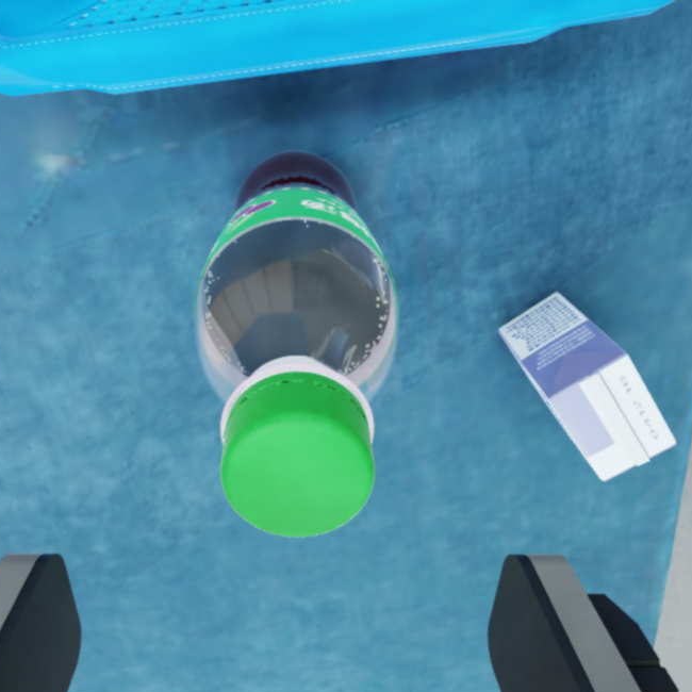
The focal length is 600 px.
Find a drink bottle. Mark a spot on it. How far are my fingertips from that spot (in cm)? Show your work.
Where the fingertips would meet: at (284, 601), depth ~ 9.0 cm
Drink bottle: at (260, 307), depth ~ 14.6 cm
Ahead = object depth - fingertip depth = 14.6 - 9.0 = 5.6 cm
Right of the fingertips ~ -0.6 cm
Down from the fingertips ~ -5.3 cm
Straight-line distance = sqrt(ahead**2 + right**2 + down**2) = sqrt(5.6**2 + (-0.6)**2 + (-5.3)**2) = 7.7 cm
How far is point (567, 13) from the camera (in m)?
0.188
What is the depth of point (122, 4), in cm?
23.0
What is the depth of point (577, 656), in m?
0.069
